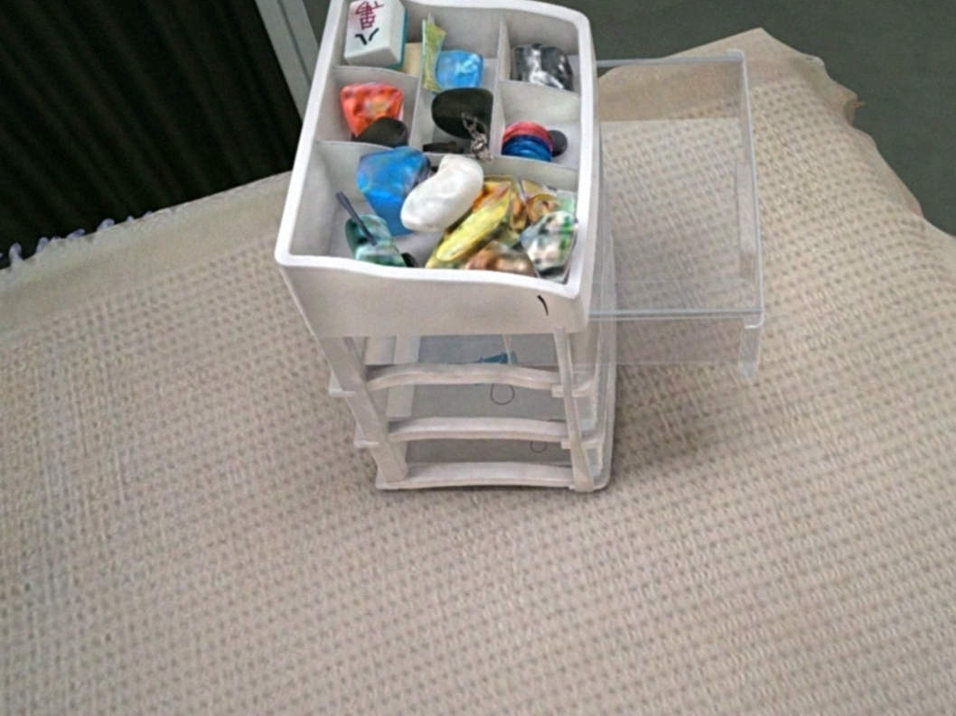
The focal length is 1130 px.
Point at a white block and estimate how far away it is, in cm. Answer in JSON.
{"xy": [388, 19], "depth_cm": 64.6}
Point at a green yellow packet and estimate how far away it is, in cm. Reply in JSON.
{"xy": [432, 40], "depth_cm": 66.4}
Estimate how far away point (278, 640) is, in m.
0.703
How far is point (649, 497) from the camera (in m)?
0.737
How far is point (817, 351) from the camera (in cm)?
78.8
